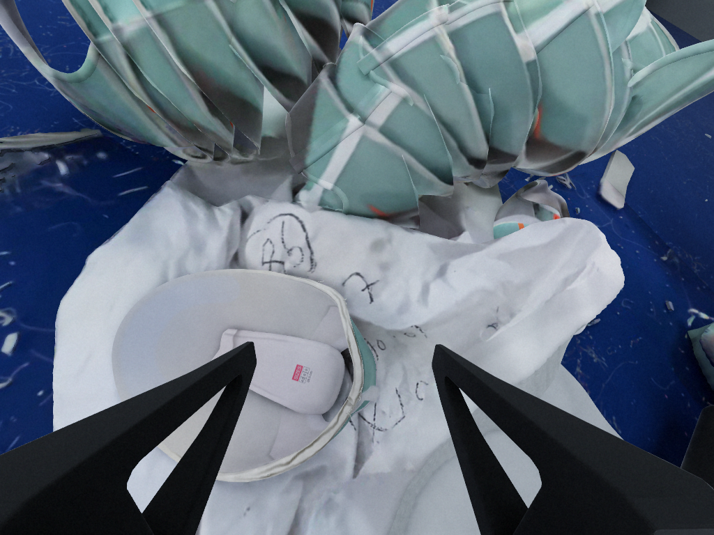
Determine whether the spot at pixel (495, 467) or the white flat strip located at (620, 171) is closer to the camera. spot at pixel (495, 467)
I'd like to know the distance between the spot at pixel (385, 400) and the spot at pixel (264, 320). In inches, please. Roughly is fine. 7
Depth of the spot at pixel (180, 246) from the viewer (inches)? Roughly is fine. 12
What distance is the spot at pixel (264, 320) from the camera at (inches)? Roughly is fine. 11
